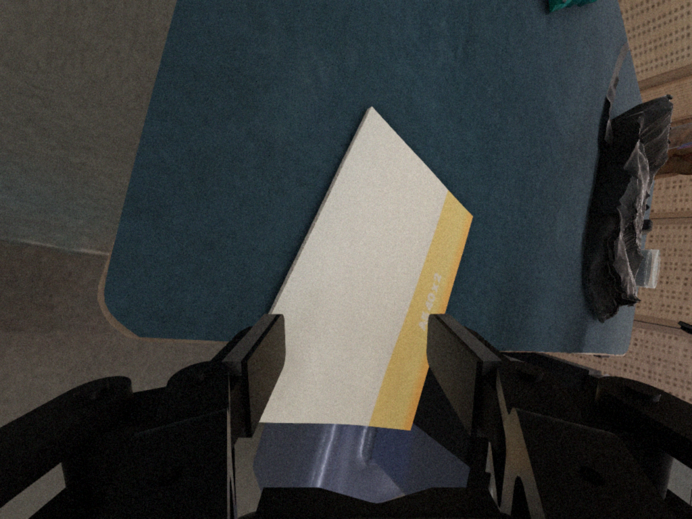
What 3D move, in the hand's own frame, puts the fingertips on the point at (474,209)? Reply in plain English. The hand-frame displacement from the fingertips to the point at (474,209) is 13.6cm right, 5.8cm up and 18.8cm forward.
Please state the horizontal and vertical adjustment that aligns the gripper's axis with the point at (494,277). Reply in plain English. To line the gripper up with the point at (494,277) in its own frame, it should move 17.9cm right and 2.3cm down.
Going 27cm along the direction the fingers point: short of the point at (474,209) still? no
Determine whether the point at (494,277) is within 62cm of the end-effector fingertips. yes
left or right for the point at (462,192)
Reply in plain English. To center on the point at (462,192), the arm must translate right.
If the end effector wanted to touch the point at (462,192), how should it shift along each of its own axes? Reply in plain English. In the end effector's own frame, reaching the point at (462,192) takes a move of 11.6cm right, 7.5cm up and 17.5cm forward.
